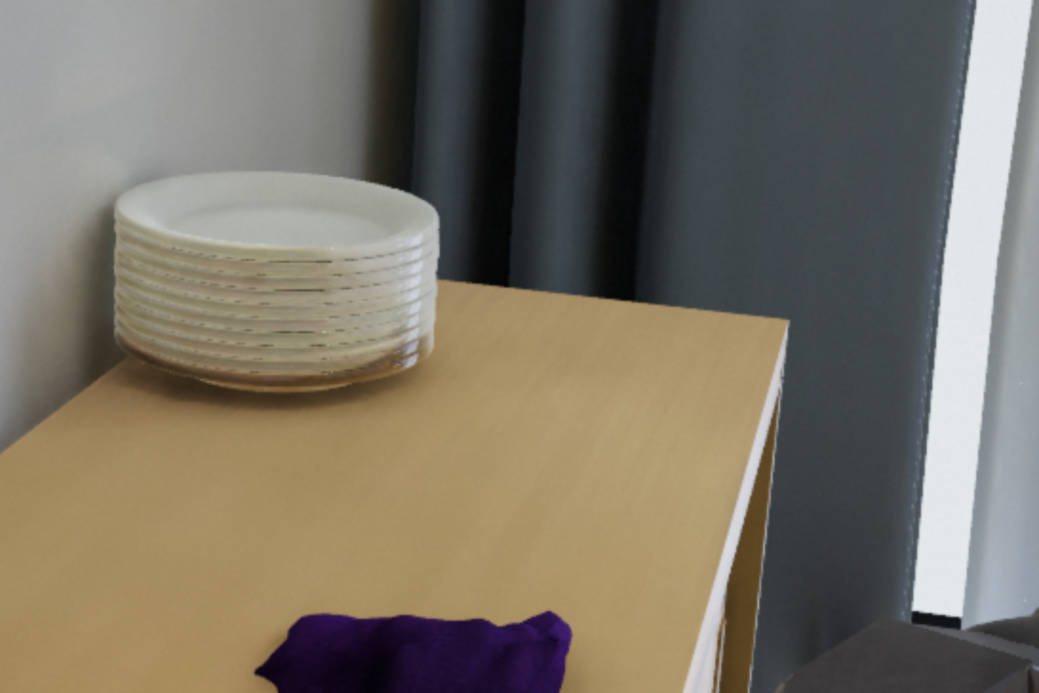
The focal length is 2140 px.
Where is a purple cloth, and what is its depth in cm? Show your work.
Position in the image: (482, 684)
Edge pixels: (264, 678), (562, 676)
Span in the image = √((562 − 264)² + (678 − 676)²) = 298 px
True span ≈ 13.0 cm
Depth = focal length × true span / span in the image = 2140 × 13.0 / 298 = 93.4 cm
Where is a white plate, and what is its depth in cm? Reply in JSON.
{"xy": [174, 353], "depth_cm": 126.9}
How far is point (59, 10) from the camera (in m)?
1.22
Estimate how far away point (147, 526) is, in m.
1.09
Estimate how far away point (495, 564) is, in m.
1.07
